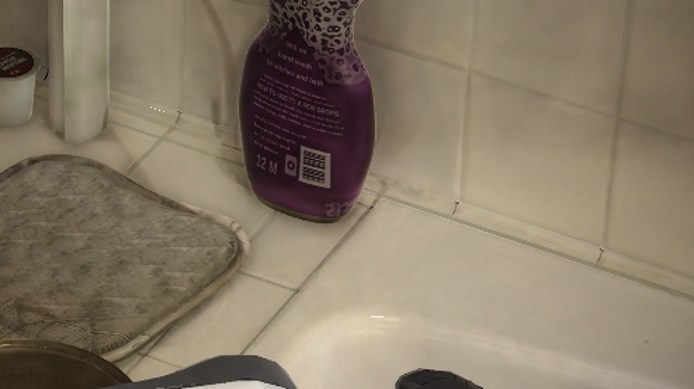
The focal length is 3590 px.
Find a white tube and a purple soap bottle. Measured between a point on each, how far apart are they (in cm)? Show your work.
White tube: at (87, 100), depth ≈ 255.6 cm
Purple soap bottle: at (315, 54), depth ≈ 242.1 cm
Difference across the image ≈ 16.1 cm
Depth difference = 255.6 − 242.1 = 13.5 cm
Straight-line distance = √(difference across the image² + depth difference²) = √(16.1² + 13.5²) = 21.0 cm
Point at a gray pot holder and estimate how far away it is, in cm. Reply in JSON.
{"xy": [162, 260], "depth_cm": 245.1}
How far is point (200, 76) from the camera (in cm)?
257.1
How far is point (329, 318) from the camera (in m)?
2.423
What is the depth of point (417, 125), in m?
2.497
